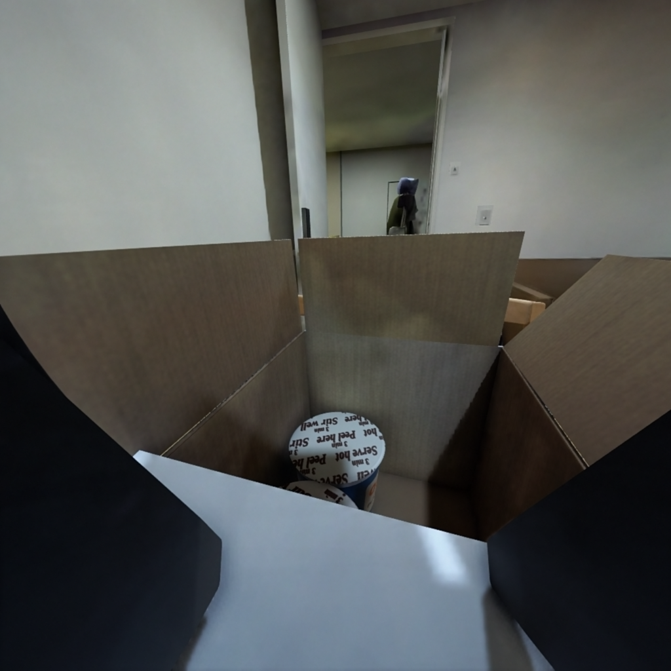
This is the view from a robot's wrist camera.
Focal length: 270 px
what is the distance from camera to the point at column 348, row 449 minus the distance to the point at column 194, row 478
Use a full sentence. -> With the point at column 194, row 478 set to zero depth, the point at column 348, row 449 sits at 15.5 centimetres.
Would you say the point at column 369, row 621 sits under 3 centimetres away from the camera? -> No
What depth would a depth sensor at the camera report for the point at column 431, row 384? Use a full sentence. -> The camera is separated from the point at column 431, row 384 by 27.5 centimetres.
What is the distance between the camera and the point at column 92, row 248? Use a full sentence. -> The point at column 92, row 248 sits 66.0 centimetres from the camera.
